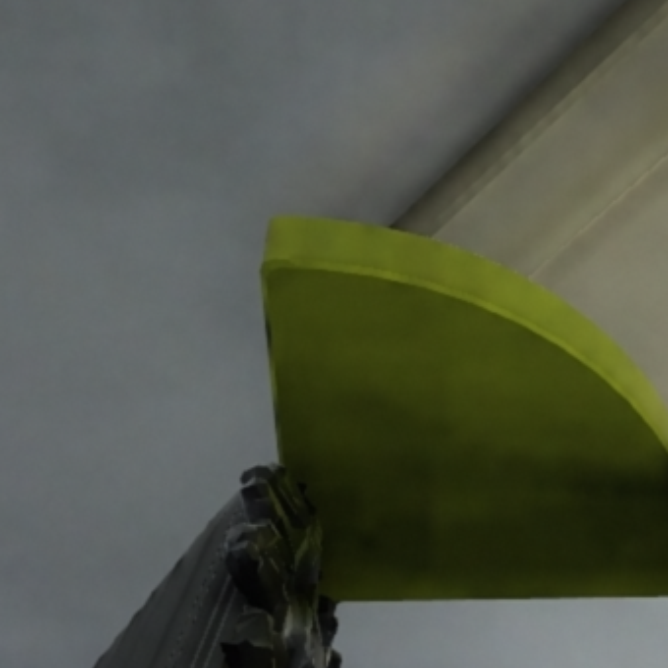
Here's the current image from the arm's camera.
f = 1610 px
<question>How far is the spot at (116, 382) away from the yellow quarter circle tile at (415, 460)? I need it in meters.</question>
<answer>0.059 m</answer>
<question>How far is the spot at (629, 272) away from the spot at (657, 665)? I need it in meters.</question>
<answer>0.056 m</answer>
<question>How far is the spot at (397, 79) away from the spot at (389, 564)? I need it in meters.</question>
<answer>0.044 m</answer>
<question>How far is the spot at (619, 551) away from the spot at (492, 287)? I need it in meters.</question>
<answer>0.020 m</answer>
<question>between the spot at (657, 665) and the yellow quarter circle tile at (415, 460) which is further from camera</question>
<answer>the spot at (657, 665)</answer>
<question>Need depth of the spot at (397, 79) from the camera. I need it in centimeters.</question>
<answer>12.6 cm</answer>
